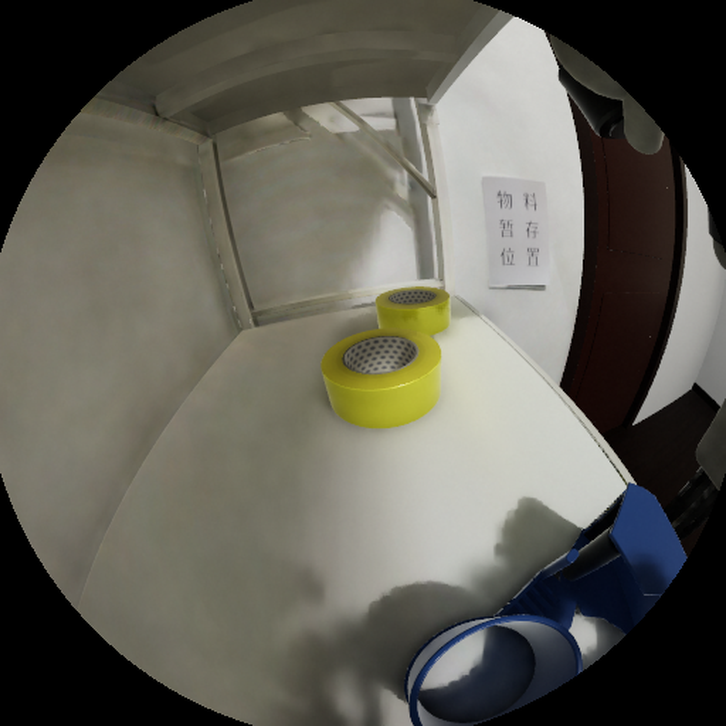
Depth reading at pixel (336, 613)? Round it. The z-distance from the camera to pixel (336, 613) is 11 cm.
In this picture, how far from the camera is the blue tape dispenser at (549, 590)? Round it. The range from the camera to the blue tape dispenser at (549, 590) is 8 cm.
If you stretched a string from pixel (336, 613) straight to pixel (304, 407), how long would it be? Round it. A string stretched from pixel (336, 613) to pixel (304, 407) would measure 21 cm.
how far away is the blue tape dispenser at (549, 590) from pixel (287, 618)
Round it. The distance of pixel (287, 618) from the blue tape dispenser at (549, 590) is about 16 cm.
How far is pixel (289, 410) from me, looking through this camera? Round it. In this image, the depth of pixel (289, 410) is roughly 29 cm.
How much is the distance from the yellow tape roll at (410, 348) to pixel (624, 302)? Round it. Measured point to point, the yellow tape roll at (410, 348) and pixel (624, 302) are 114 cm apart.
Find the distance between the yellow tape roll at (410, 348) and the camera. Round it. The yellow tape roll at (410, 348) lies at roughly 29 cm from the camera.
